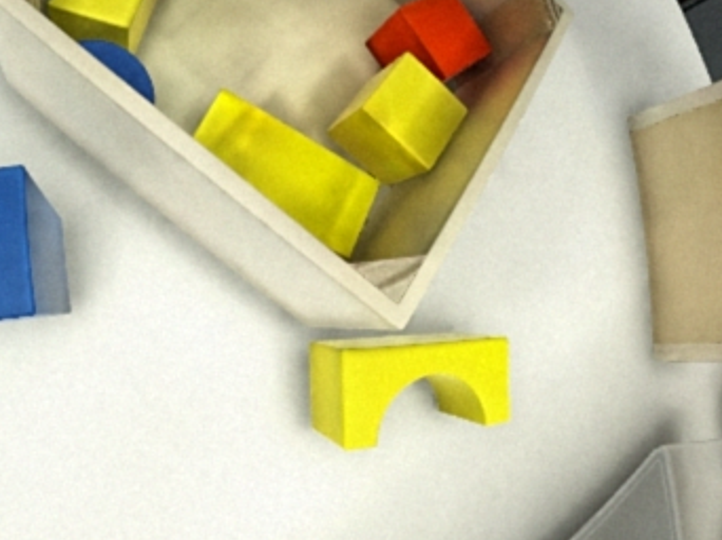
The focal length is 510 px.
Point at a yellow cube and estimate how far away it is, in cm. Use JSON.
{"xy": [402, 100], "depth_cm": 15.7}
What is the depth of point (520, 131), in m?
0.222
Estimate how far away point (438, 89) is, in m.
0.164
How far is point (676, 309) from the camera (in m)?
0.231
